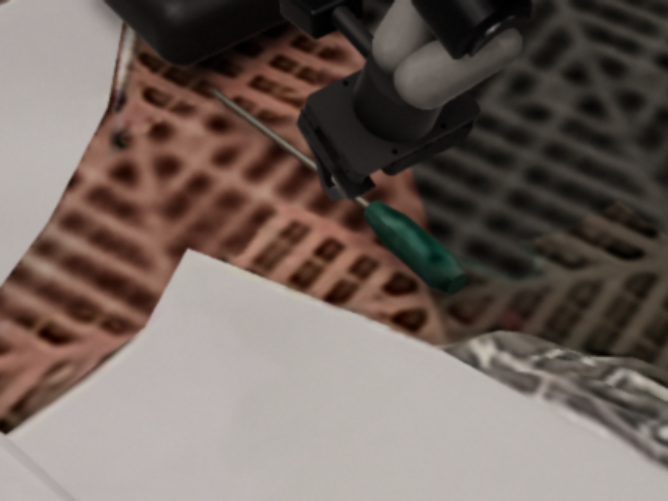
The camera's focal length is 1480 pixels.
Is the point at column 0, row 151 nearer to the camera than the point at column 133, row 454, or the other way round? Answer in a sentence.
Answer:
For the point at column 133, row 454 versus the point at column 0, row 151, closer to the camera is the point at column 133, row 454.
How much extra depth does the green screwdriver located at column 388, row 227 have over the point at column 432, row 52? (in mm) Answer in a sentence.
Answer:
Relative to the point at column 432, row 52, the green screwdriver located at column 388, row 227 is further back by 228 mm.
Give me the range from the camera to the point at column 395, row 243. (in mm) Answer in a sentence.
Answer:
The camera's distance to the point at column 395, row 243 comes out to 1117 mm.
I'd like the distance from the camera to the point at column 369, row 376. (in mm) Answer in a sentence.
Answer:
Along the camera's viewing axis, the point at column 369, row 376 is 1038 mm out.
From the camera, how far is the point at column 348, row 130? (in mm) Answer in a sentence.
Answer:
The point at column 348, row 130 lies at roughly 949 mm from the camera.
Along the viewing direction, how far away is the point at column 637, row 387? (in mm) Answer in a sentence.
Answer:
From the viewpoint of this photo, the point at column 637, row 387 is 1038 mm away.
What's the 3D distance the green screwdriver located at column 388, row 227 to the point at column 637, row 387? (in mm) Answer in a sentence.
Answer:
The point at column 637, row 387 lies at a distance from the green screwdriver located at column 388, row 227 of about 221 mm.
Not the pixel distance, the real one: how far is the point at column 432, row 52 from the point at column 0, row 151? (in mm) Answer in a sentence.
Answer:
The point at column 0, row 151 lies at a distance from the point at column 432, row 52 of about 461 mm.
